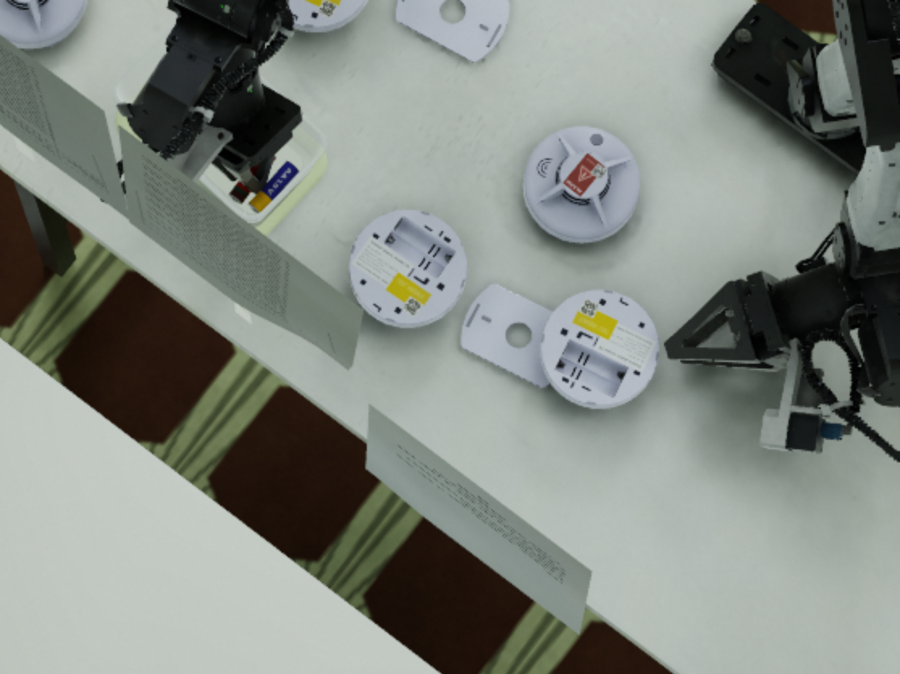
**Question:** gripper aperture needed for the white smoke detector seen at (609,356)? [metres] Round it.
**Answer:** 0.1

